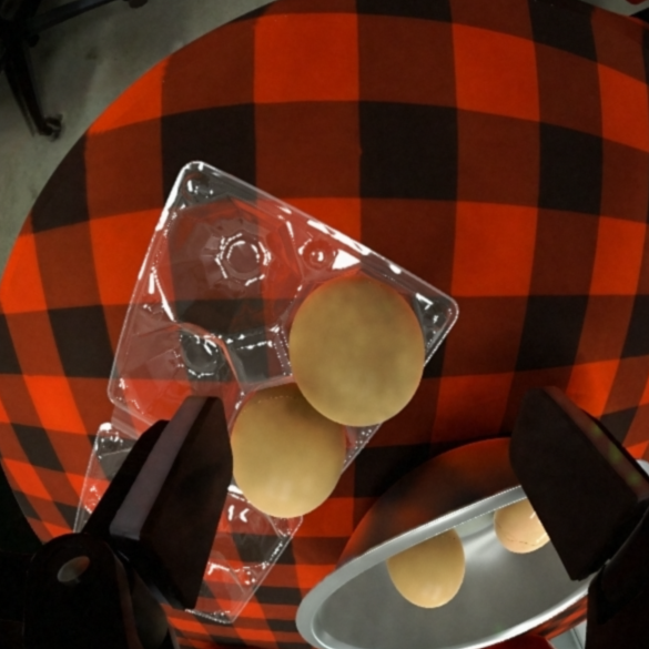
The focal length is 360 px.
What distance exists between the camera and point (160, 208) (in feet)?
0.43

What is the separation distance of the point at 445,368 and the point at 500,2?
0.575 ft

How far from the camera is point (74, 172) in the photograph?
124mm

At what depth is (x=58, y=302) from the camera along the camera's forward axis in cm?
14.7

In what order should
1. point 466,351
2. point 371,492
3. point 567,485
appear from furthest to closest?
point 371,492 > point 466,351 > point 567,485

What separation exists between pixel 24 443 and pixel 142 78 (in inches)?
9.79

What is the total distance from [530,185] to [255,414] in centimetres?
14.5

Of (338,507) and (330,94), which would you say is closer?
(330,94)

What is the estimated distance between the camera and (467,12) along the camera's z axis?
3.96 inches

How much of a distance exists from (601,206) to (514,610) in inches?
10.25

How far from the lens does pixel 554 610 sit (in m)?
0.15

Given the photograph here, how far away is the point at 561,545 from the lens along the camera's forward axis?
46 millimetres

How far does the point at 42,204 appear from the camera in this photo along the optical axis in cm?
12.9

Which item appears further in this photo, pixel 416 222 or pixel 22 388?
pixel 22 388

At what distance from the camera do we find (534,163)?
0.12m

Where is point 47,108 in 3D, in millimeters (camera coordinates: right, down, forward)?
(-845, -648, 703)

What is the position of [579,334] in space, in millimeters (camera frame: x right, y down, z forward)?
(134, 6, 154)

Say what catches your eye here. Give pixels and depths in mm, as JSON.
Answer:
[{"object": "egg", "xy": [358, 350], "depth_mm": 87}]
